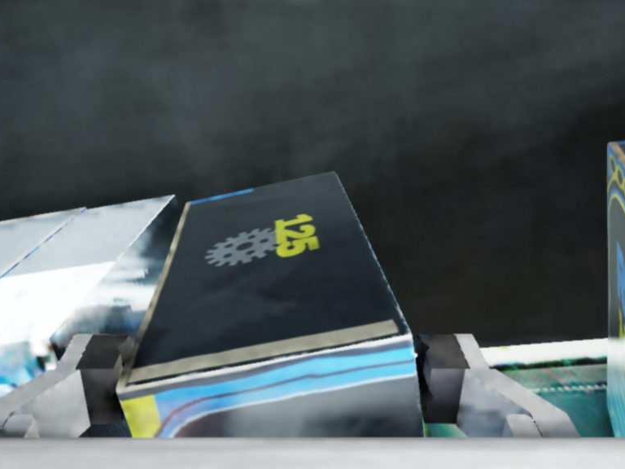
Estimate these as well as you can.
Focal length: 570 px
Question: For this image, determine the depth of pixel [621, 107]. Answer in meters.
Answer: 0.328

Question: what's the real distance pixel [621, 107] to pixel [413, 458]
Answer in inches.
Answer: 11.6

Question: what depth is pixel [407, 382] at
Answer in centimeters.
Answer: 14.4

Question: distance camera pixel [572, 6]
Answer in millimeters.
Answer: 310

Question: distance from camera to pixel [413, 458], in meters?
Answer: 0.103

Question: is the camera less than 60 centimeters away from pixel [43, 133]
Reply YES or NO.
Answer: YES

